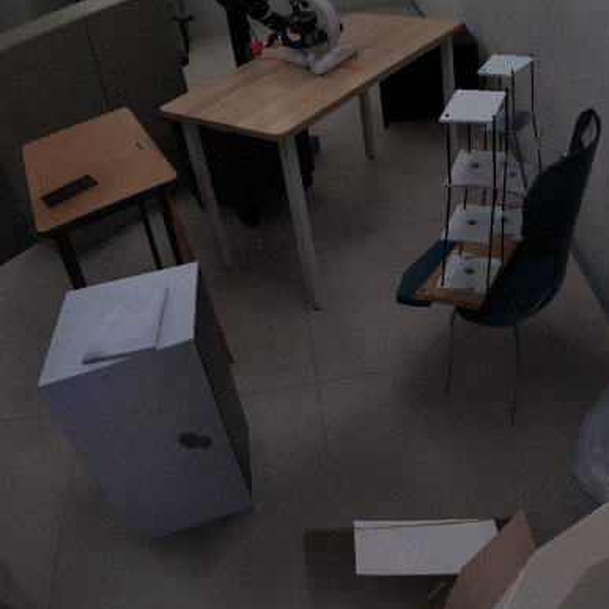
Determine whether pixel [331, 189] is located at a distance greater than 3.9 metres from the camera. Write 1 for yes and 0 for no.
0
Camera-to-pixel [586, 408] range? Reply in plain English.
Around 1.72 metres.
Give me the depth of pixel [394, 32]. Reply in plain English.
Its depth is about 2.36 metres.
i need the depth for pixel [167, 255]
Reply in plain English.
Pixel [167, 255] sits about 2.70 metres away.
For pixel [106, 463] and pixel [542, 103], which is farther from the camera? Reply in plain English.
Pixel [542, 103] is the farther one.
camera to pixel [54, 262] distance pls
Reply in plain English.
Roughly 2.80 metres.
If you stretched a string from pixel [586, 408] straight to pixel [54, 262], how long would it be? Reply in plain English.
Roughly 2.36 metres.
